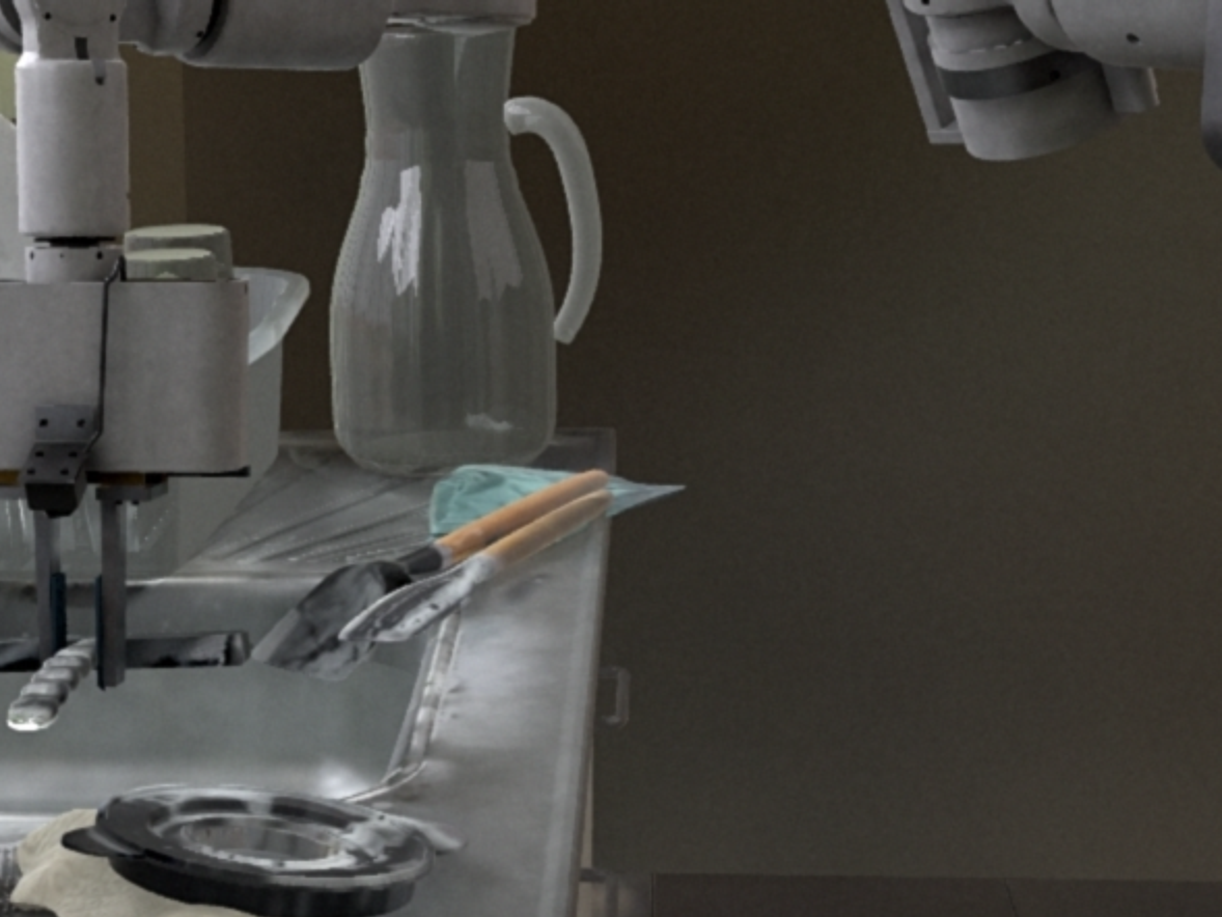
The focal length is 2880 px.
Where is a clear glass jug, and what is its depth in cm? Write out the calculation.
Pixel: (426, 380)
Edges: (344, 239), (599, 270)
Size in pixels = sqrt((599 - 344)^2 + (270 - 239)^2) = 257 px
Physical size: about 16.6 cm
Distance from the camera = focal length * physical size / size in pixels = 2880 * 16.6 / 257 = 186.0 cm
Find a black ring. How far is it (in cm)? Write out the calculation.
Pixel: (158, 839)
Edges: (95, 821), (417, 879)
Size in pixels = sqrt((417 - 95)^2 + (879 - 821)^2) = 327 px
Physical size: about 12.6 cm
Distance from the camera = focal length * physical size / size in pixels = 2880 * 12.6 / 327 = 111.0 cm
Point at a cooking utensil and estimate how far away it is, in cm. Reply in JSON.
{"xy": [401, 606], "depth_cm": 154.0}
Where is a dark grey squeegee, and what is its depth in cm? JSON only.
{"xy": [63, 664], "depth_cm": 135.3}
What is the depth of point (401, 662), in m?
1.61
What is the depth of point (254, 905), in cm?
107.4
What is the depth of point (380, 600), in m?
1.57
